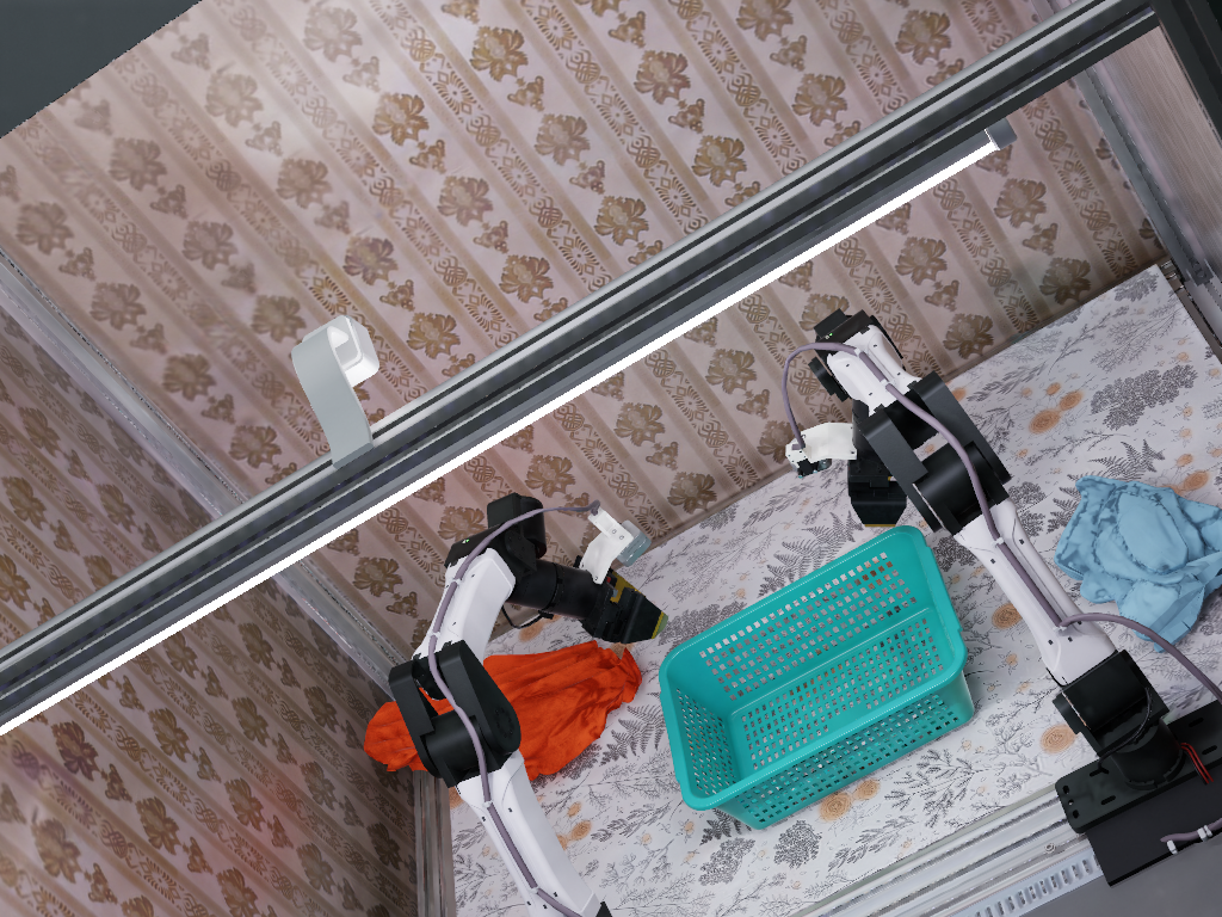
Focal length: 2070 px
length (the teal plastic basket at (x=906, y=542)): 36cm
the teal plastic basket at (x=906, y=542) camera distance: 236cm
